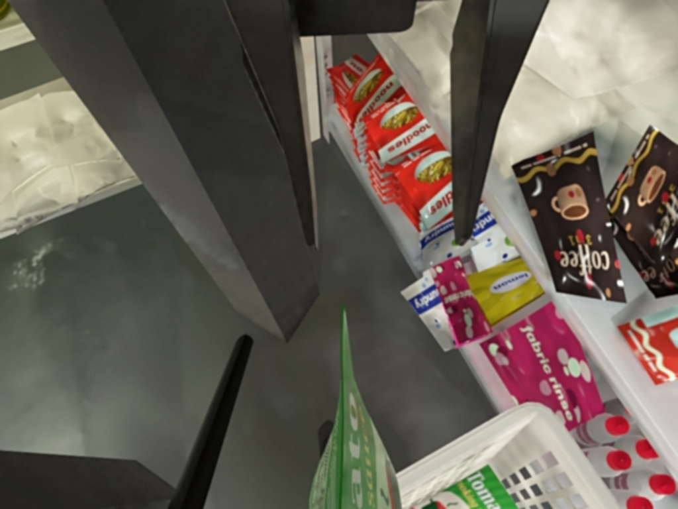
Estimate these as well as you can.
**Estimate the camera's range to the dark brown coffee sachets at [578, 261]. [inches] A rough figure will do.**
24 inches.

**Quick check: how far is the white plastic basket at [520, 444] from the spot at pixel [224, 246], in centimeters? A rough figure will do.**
Looks like 45 centimeters.

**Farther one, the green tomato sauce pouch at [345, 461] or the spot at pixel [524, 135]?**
My answer is the spot at pixel [524, 135].

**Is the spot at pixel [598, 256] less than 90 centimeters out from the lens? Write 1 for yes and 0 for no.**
1

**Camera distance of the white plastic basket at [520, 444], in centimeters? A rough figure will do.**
53 centimeters or so.

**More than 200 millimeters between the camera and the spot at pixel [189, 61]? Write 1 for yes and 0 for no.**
1

